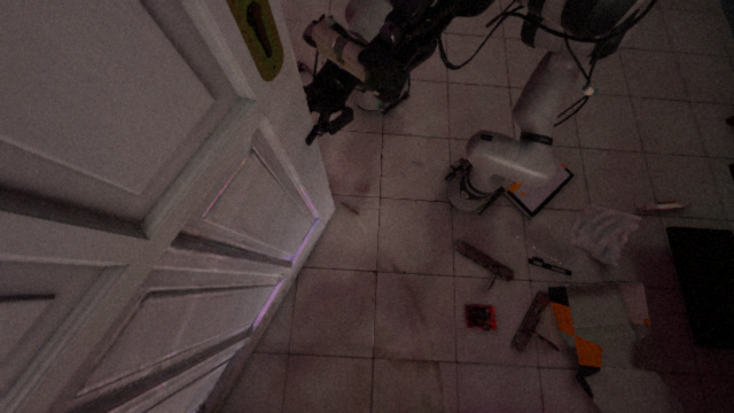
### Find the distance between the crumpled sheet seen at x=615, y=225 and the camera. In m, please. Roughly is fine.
1.06 m

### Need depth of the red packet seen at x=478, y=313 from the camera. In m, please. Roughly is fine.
1.01 m

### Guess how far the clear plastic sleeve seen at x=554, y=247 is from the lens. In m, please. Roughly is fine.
1.09 m

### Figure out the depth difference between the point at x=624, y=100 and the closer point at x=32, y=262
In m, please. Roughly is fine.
1.11 m

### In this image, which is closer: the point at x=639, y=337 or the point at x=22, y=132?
the point at x=22, y=132

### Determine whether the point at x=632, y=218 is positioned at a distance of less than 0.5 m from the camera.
no

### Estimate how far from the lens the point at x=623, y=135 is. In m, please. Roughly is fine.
1.25 m

